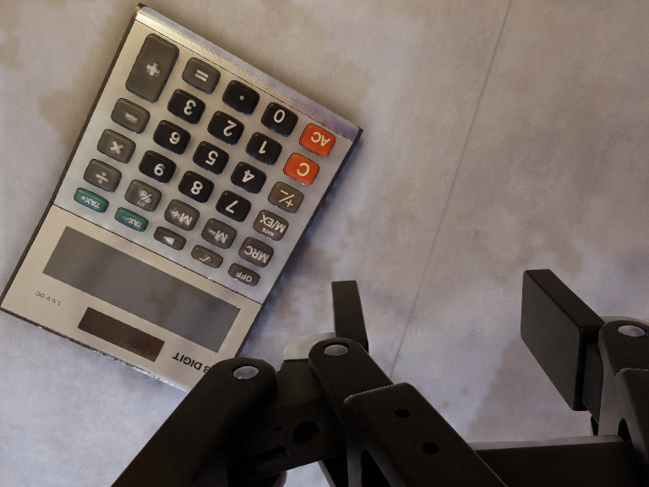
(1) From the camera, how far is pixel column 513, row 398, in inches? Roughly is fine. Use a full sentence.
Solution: The distance between the lens and pixel column 513, row 398 is 12in.
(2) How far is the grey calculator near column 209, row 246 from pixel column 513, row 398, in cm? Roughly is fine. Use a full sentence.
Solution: Going straight from the grey calculator near column 209, row 246 to pixel column 513, row 398 covers 18cm.
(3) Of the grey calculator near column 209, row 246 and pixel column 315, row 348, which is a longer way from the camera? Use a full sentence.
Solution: In terms of distance to the camera, between the grey calculator near column 209, row 246 and pixel column 315, row 348 the larger belongs to the grey calculator near column 209, row 246.
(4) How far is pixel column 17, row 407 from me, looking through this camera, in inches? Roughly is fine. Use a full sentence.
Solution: The z-distance from the camera to pixel column 17, row 407 is 12in.
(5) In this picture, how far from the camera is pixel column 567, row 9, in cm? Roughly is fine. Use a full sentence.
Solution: Looking through the camera, pixel column 567, row 9 is about 24cm away.
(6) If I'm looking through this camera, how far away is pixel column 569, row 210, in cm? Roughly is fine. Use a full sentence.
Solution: The range from the camera to pixel column 569, row 210 is 27cm.
